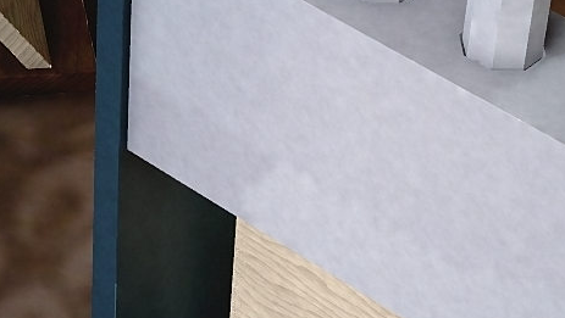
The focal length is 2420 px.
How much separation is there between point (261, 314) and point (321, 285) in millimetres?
41

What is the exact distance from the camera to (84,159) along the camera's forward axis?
3.477 feet

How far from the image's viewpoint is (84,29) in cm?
111.2

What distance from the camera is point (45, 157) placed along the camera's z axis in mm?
1059

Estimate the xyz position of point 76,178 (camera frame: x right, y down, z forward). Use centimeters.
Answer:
(-8.9, 0.8, 104.9)

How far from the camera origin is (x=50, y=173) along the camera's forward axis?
105.1cm

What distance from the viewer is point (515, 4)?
707mm

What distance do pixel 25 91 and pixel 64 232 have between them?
9.3 centimetres

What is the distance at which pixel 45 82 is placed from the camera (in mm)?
1087

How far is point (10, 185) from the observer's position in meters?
1.043

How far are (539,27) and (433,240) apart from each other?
79mm

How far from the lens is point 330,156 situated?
767mm

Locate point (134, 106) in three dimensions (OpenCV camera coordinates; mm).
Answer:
(-50, -18, 824)

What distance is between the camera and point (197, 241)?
2.970 feet

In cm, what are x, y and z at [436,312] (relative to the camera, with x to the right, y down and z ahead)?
(4.9, 4.9, 76.8)

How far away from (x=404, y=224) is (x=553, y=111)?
0.075 meters
